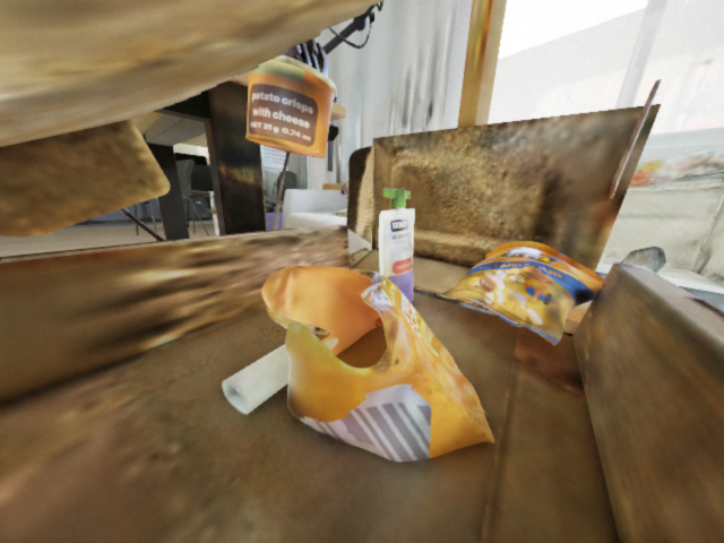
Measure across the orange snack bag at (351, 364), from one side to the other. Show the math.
Actual size ≈ 9.8 cm
Opposite edges: (288, 380), (440, 343)
Apparent size = √((440 - 288)² + (380 - 343)²) = 156 px
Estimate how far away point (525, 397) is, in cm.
15.1
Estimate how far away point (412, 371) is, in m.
0.111
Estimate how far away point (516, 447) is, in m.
0.120
